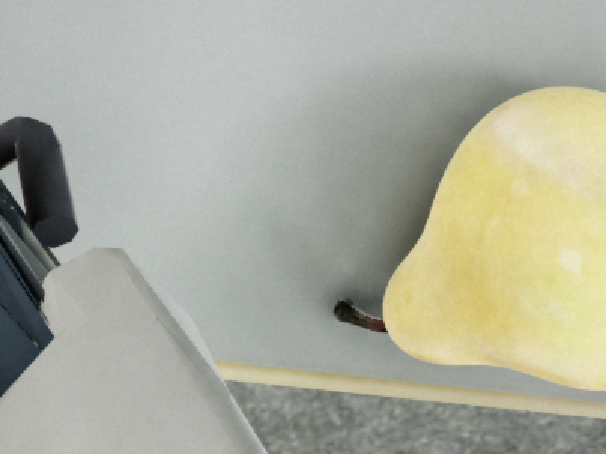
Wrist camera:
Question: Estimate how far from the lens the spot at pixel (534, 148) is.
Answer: Roughly 18.8 cm

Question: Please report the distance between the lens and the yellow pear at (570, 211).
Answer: Roughly 18.0 cm

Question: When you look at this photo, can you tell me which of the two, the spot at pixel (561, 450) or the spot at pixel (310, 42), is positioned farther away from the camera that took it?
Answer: The spot at pixel (561, 450)

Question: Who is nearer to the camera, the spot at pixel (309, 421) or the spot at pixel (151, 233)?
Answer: The spot at pixel (151, 233)

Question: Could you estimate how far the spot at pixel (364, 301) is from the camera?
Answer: Roughly 26.3 cm

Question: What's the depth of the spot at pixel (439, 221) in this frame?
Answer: Roughly 20.4 cm

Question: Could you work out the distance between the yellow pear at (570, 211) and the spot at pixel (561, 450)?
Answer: Roughly 128.1 cm

